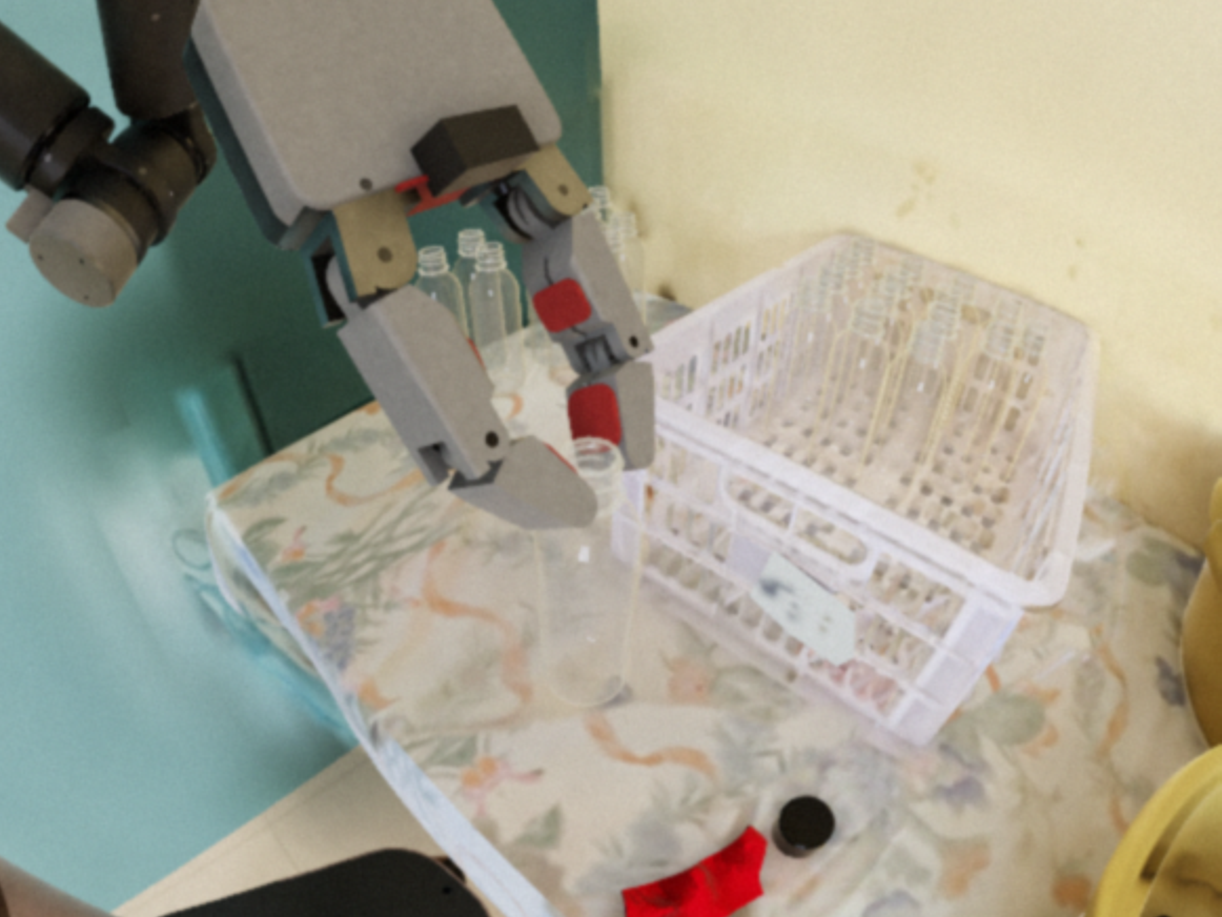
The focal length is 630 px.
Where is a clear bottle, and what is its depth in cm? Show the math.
Location: (571, 600)
Opposite edges: (536, 572), (639, 572)
Size in pixels = 639 - 536 = 103 px
True size ≈ 4.9 cm
Depth = focal length * true size / size in pixels = 630 * 4.9 / 103 = 30.0 cm
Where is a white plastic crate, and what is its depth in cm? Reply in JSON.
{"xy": [920, 693], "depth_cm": 32.8}
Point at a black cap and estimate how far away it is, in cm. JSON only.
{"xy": [808, 812], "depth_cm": 31.4}
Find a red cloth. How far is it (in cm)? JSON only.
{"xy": [699, 897], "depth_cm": 27.8}
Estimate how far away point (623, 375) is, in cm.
27.9
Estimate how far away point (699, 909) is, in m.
0.276
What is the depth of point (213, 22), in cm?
16.3
